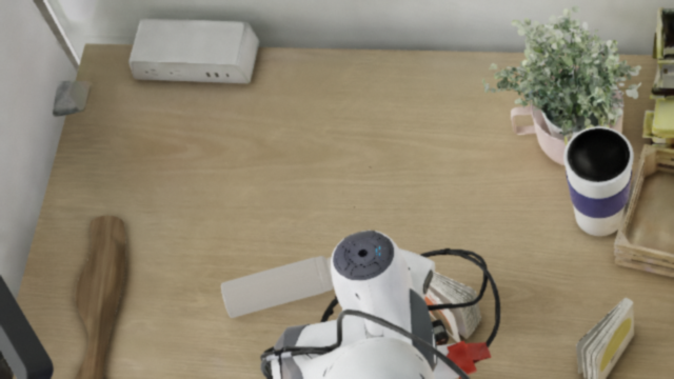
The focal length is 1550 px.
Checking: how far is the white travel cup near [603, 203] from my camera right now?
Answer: Roughly 203 centimeters
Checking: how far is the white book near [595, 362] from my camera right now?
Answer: Roughly 195 centimeters
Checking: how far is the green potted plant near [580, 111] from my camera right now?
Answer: Roughly 207 centimeters
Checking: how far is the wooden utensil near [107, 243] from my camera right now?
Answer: Roughly 224 centimeters
